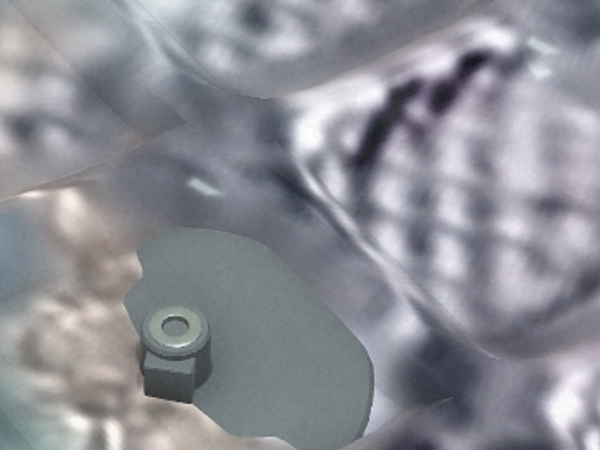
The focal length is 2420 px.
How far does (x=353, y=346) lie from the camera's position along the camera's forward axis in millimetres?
393

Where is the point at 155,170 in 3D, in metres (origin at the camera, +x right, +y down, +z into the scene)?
(-0.024, -0.009, 0.410)

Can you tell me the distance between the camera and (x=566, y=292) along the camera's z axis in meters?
0.41

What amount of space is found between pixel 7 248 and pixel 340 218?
58 millimetres

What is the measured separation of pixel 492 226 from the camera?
1.380 ft

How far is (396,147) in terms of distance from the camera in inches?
17.03

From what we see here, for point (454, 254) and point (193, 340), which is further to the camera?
point (454, 254)

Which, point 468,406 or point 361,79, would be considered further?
point 361,79

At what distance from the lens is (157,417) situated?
0.38 meters

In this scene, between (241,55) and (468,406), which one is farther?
(241,55)

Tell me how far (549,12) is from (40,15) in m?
0.09

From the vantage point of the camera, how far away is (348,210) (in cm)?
42.0

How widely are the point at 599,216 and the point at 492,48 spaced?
1.61 inches

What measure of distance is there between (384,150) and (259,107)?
24 millimetres

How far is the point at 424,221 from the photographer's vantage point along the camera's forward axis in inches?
16.53

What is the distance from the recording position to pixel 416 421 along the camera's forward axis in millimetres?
377

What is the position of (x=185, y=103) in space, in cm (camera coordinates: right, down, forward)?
(-2.0, -2.1, 42.3)
